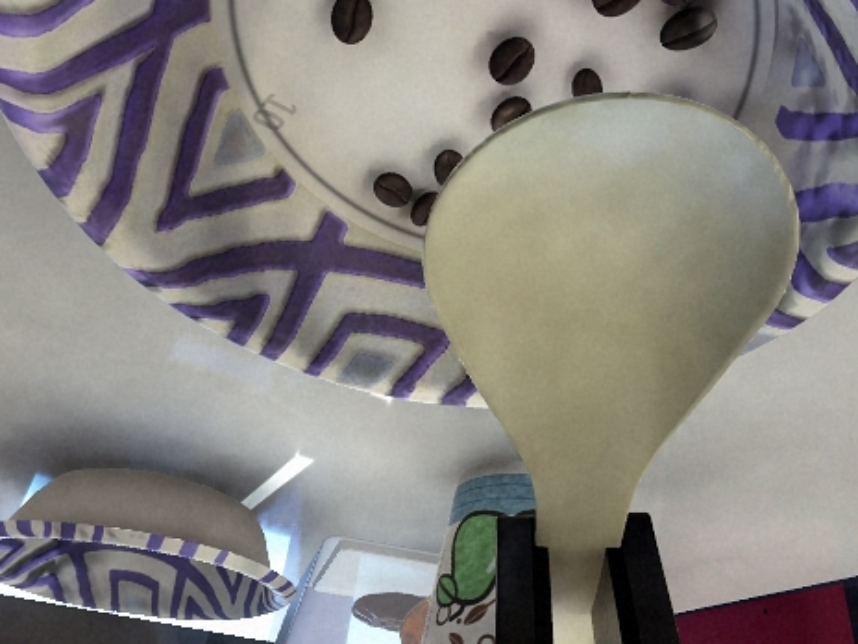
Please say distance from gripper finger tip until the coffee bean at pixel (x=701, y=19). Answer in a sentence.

The coffee bean at pixel (x=701, y=19) sits 9.3 centimetres from the gripper's fingertips.

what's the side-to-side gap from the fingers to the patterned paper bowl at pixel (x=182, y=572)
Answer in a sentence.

Measured sideways from the fingers, the position of the patterned paper bowl at pixel (x=182, y=572) is 18.8 centimetres left.

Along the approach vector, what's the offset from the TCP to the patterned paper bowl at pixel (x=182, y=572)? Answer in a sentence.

For the fingertips to be even with the patterned paper bowl at pixel (x=182, y=572), the arm must advance 17.3 centimetres.

